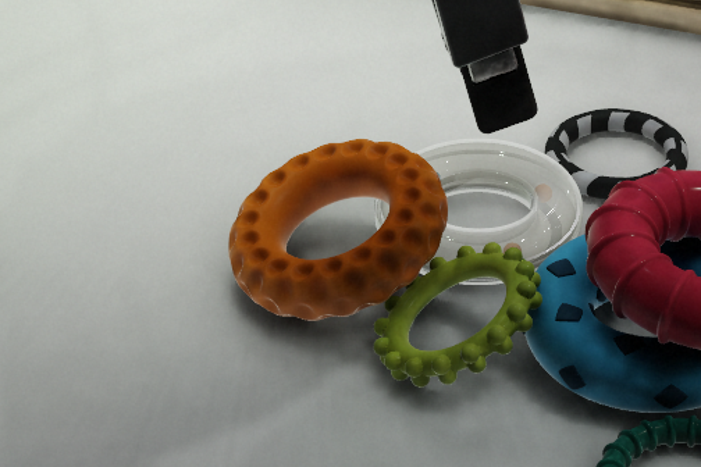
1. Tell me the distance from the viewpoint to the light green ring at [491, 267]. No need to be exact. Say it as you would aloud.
One hundred centimetres
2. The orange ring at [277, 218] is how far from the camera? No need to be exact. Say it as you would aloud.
One hundred four centimetres
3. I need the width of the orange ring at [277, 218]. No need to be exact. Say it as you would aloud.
Nine centimetres
